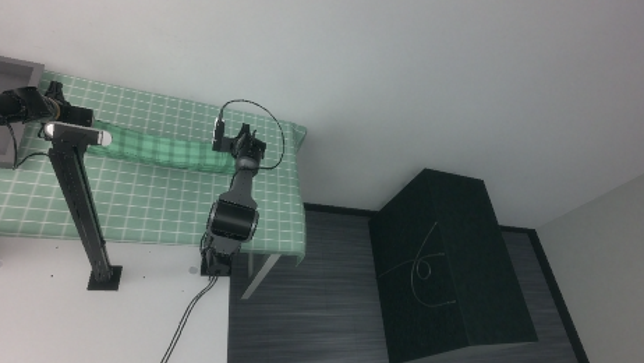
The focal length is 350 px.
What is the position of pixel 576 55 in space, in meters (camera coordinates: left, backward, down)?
(-1.025, -1.388, -0.504)

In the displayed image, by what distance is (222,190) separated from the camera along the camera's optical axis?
128.3cm

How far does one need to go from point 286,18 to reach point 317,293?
1.411 meters

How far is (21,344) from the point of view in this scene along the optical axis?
0.873 metres

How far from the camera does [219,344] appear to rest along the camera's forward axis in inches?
39.94

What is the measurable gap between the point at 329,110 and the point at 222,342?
98.9 cm

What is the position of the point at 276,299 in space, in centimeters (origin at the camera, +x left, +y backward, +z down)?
(23.5, -189.3, 63.8)

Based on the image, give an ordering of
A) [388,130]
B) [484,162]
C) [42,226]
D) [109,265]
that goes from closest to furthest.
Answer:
[109,265], [42,226], [388,130], [484,162]

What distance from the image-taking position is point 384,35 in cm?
126.4

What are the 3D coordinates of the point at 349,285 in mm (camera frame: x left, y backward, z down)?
(-173, -2093, 629)

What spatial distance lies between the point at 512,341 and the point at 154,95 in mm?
1785

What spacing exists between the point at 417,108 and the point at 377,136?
23.7 centimetres

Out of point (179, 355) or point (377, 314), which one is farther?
point (377, 314)

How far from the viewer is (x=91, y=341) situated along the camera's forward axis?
0.920 metres

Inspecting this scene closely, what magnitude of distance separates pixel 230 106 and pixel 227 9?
41.5 cm

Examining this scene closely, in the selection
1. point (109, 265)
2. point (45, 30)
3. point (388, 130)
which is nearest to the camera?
point (109, 265)

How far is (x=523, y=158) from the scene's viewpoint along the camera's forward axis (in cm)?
198.9

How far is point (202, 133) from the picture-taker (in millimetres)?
1385

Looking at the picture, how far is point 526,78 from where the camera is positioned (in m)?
1.476

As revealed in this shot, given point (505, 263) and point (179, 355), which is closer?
point (179, 355)

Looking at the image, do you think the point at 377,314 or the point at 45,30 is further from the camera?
the point at 377,314

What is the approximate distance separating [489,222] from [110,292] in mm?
1702

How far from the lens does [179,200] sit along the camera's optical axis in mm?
1207
